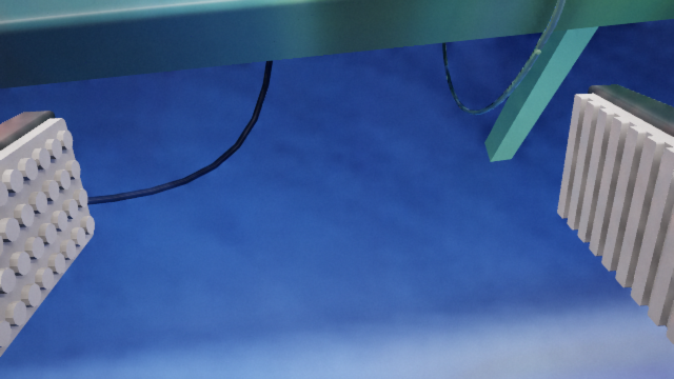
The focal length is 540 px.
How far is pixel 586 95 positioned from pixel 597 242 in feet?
0.08

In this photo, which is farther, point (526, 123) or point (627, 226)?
point (526, 123)

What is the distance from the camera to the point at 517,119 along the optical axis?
914 millimetres

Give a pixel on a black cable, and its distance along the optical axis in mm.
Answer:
[268,65], 347 mm

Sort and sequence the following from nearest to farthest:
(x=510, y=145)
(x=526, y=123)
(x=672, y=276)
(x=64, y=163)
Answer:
1. (x=672, y=276)
2. (x=64, y=163)
3. (x=526, y=123)
4. (x=510, y=145)

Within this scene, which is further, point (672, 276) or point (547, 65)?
point (547, 65)

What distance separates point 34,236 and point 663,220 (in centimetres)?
8.4

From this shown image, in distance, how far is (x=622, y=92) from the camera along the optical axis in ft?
0.27

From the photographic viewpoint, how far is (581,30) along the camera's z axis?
0.71 meters

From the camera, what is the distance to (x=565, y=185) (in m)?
0.09

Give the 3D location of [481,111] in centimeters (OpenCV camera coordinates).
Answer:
(8.7, -4.7, 32.2)

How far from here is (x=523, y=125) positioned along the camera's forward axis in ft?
3.08

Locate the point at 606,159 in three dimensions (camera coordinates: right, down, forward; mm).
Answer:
(39, -4, 78)

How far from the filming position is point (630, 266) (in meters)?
0.07

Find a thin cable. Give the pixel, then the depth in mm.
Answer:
(554, 16), 211 mm

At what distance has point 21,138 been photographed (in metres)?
0.08

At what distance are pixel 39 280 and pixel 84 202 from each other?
18 millimetres

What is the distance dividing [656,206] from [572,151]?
0.94 inches

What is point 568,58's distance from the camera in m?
0.77
